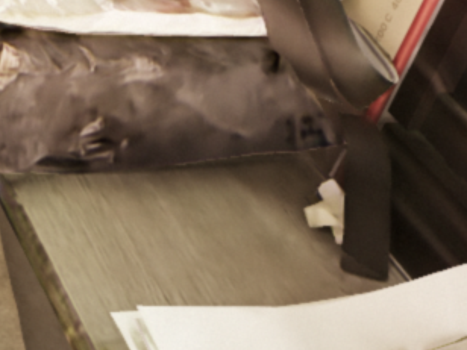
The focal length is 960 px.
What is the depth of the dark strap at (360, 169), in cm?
59.7
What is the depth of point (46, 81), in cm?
45.6
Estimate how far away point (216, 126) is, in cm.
55.0
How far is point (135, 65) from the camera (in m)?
0.48
